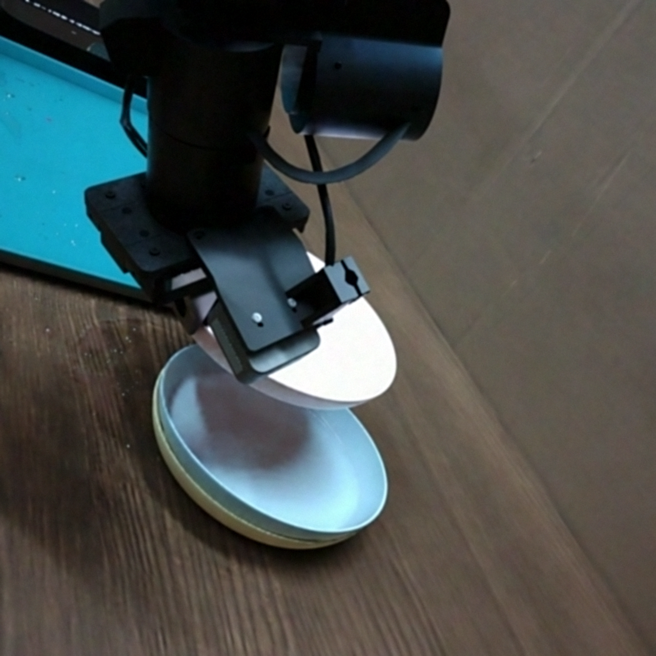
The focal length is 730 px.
Query: Does the gap between the lens and pixel x=470, y=580 exceed 1000 mm? (yes/no)
Result: no
Query: How far is pixel x=224, y=286 away from pixel x=213, y=161? Measure in millimetres.
Result: Best guess: 57 mm.
Query: Depth estimate for pixel x=472, y=411, please. Measure in millimetres.
Result: I'd estimate 792 mm.
Query: Please report the distance between the lens and pixel x=213, y=161. Measure in millimetres.
Result: Estimated at 328 mm.
Query: Range to pixel x=512, y=113? Measure in millimetres.
Result: Somewhere near 888 mm.
Query: Check: pixel x=296, y=316 nearer than 570 mm to camera? (yes/no)
Result: yes
Query: How far does the camera sit from pixel x=18, y=591? Measure in millimetres.
Result: Depth: 363 mm.
Query: Quick one: depth of pixel x=224, y=286? Measure in millimetres.
Result: Roughly 338 mm.
